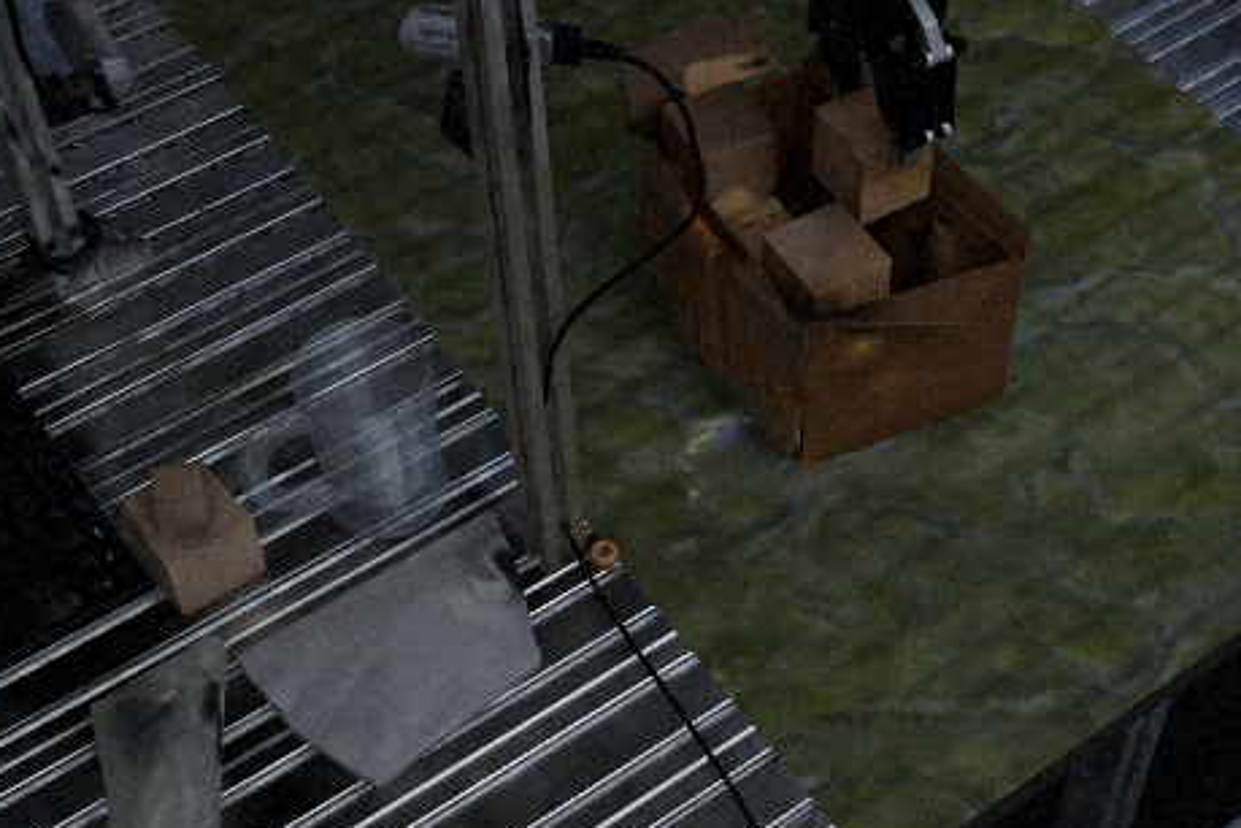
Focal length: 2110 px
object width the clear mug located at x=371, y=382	0.1 m
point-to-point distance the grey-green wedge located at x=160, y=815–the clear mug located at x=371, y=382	0.3 m
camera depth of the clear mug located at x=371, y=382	1.4 m
